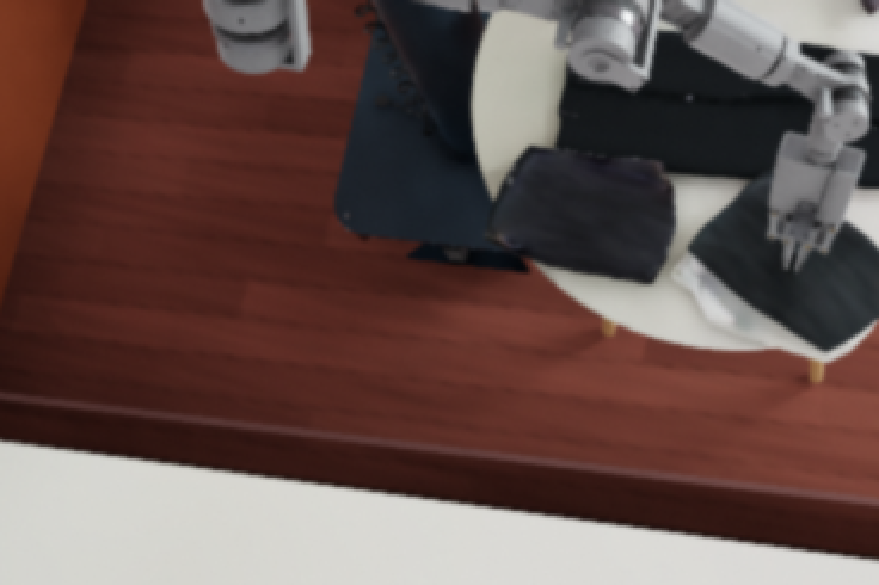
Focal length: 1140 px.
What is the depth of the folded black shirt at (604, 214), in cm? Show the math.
Physical size ≈ 26.2 cm
Endpoints: (497, 196), (675, 226)
Size in pixels = √((675 − 497)² + (226 − 196)²) = 181 px
Depth = focal length × physical size ÷ size in pixels = 1140 × 26.2 ÷ 181 = 165.0 cm
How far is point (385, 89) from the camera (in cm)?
232.9
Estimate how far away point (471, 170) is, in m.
2.256
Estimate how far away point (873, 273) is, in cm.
152.4
